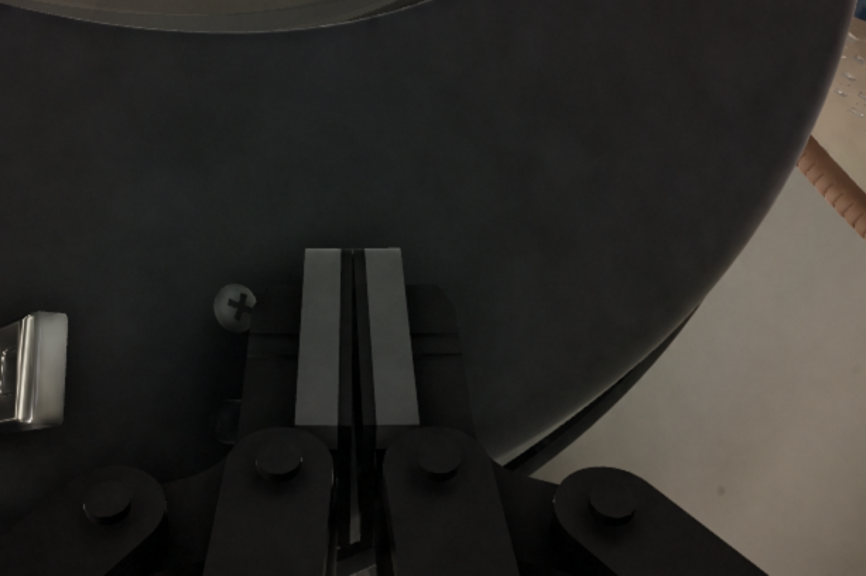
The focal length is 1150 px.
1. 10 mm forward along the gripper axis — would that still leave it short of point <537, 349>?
Yes.
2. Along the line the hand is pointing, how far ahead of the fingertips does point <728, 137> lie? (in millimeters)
Something like 83 mm.
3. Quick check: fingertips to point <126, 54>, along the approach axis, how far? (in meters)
Estimated 0.029 m.
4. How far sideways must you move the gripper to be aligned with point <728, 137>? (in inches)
Roughly 3.2 in right.
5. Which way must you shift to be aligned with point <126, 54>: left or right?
I'm going with left.
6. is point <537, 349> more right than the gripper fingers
Yes.
